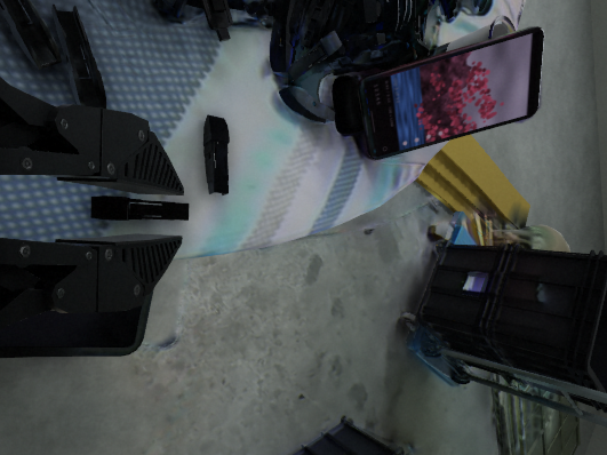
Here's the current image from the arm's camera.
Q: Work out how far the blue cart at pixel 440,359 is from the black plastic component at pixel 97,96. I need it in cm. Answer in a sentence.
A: The direct distance between the blue cart at pixel 440,359 and the black plastic component at pixel 97,96 works out to 186.6 cm.
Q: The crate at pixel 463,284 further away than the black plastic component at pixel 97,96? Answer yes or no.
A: yes
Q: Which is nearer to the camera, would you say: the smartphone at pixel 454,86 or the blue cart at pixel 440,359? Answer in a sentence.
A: Between the smartphone at pixel 454,86 and the blue cart at pixel 440,359, the one that comes first in depth is the smartphone.
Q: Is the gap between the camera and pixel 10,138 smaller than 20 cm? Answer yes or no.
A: yes
